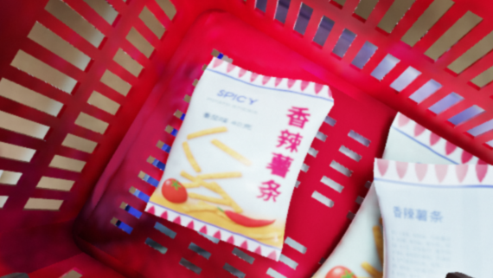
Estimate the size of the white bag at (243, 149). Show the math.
Physical span ≈ 10.7 cm
Edge pixels: (211, 236), (270, 77)
Span in the image = sqrt((270 - 211)^2 + (236 - 77)^2) = 170 px
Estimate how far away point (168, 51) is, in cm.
28.5
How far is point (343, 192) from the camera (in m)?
0.293
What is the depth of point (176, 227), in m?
0.292
